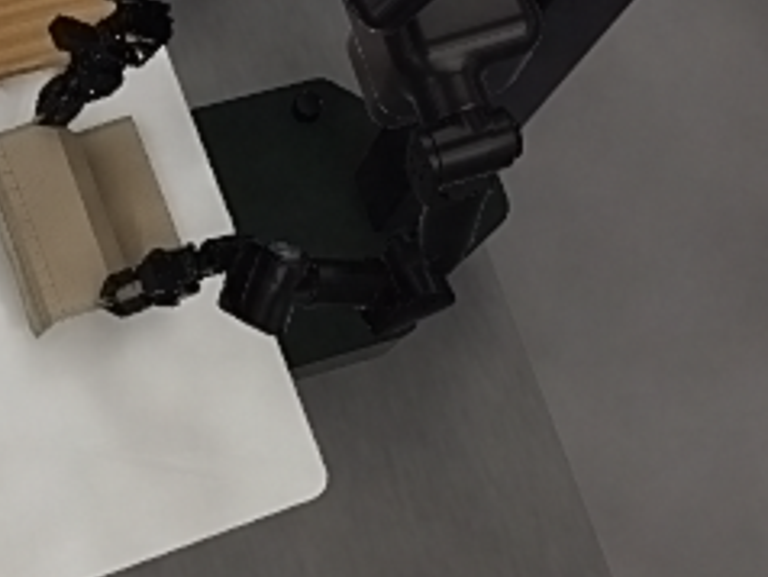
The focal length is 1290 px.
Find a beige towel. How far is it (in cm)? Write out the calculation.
Position in the image: (53, 246)
Edge pixels: (0, 240), (157, 182)
Apparent span = sqrt((157 - 0)^2 + (240 - 182)^2) = 167 px
True span ≈ 28.6 cm
Depth = focal length * true span / apparent span = 1290 * 28.6 / 167 = 220.9 cm
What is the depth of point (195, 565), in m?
2.88
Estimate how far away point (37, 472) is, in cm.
209.2
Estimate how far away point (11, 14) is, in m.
2.26
